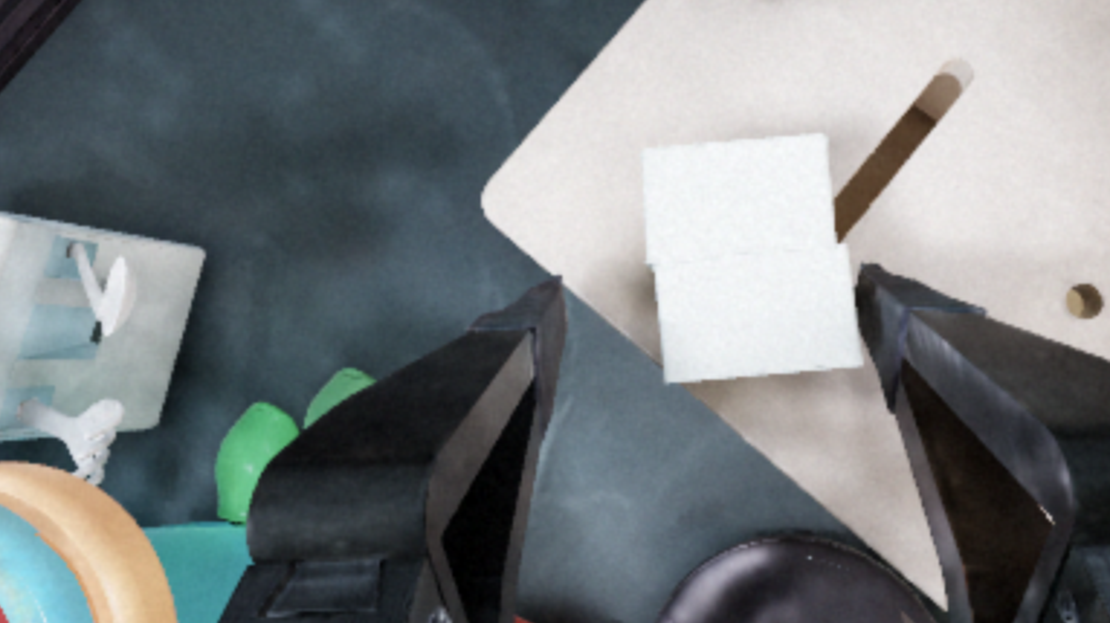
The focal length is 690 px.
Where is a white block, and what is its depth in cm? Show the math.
Pixel: (699, 325)
Edges: (661, 323), (854, 304)
Size in pixels = sqrt((854 - 661)^2 + (323 - 304)^2) = 194 px
Physical size ≈ 3.5 cm
Depth = focal length * physical size / size in pixels = 690 * 3.5 / 194 = 12.4 cm
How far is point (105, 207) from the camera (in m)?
0.304
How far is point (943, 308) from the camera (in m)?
0.117
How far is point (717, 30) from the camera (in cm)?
17.4
